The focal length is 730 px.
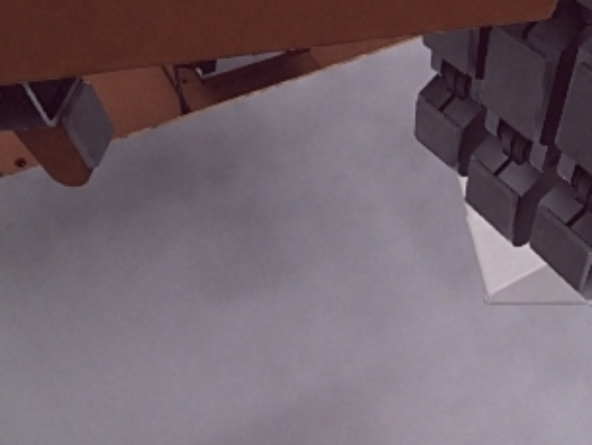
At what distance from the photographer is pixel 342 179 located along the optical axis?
400 mm

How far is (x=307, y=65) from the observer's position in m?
0.873

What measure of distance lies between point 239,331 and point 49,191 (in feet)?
0.392

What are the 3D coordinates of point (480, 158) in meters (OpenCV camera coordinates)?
(0.072, -0.025, 0.280)

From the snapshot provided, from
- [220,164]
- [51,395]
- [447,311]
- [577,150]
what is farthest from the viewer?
[220,164]

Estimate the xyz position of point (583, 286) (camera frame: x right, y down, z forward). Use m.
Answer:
(0.100, 0.022, 0.250)

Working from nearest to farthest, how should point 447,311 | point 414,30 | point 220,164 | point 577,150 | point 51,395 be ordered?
point 414,30 → point 577,150 → point 51,395 → point 447,311 → point 220,164

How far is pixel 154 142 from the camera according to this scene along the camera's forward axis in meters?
0.394

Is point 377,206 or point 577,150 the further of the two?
point 377,206

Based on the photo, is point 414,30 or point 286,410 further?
point 286,410

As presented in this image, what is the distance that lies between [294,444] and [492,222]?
0.431ft

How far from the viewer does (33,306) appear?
34.1 centimetres

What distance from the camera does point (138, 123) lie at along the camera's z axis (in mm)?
815

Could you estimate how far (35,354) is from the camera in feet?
1.083

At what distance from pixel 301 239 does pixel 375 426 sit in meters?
0.100

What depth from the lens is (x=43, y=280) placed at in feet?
1.140

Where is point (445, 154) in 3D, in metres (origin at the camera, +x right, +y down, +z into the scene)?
(0.063, -0.028, 0.302)

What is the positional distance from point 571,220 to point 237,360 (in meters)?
0.167

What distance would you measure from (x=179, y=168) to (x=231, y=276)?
69 mm

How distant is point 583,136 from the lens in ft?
0.725

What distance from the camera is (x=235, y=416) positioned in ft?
1.077

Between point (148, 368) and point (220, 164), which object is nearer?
point (148, 368)

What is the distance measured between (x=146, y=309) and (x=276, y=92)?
0.151 m
